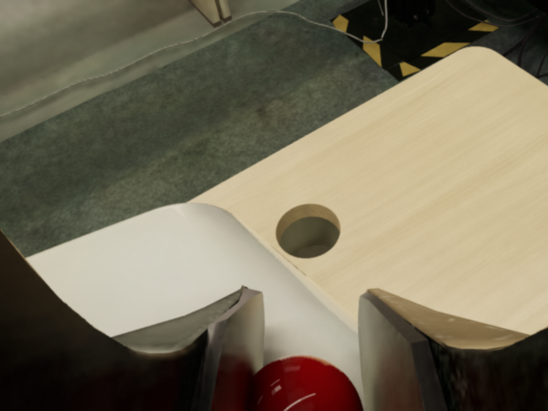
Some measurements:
Checking: how far is the point at column 270, row 68 from my camera right now (feet)? Tell me briefly. It's roughly 5.1 ft from the lens.
what depth is the point at column 58, row 175 at
Answer in feet. Tell me briefly. Looks like 4.7 ft.
does the point at column 263, row 135 sit further than 9 ft away from the lens
Reply YES or NO. NO.
Is it the point at column 33, row 277 or the point at column 113, row 31 that's closer to the camera? Tell me briefly. The point at column 33, row 277 is nearer the lens.
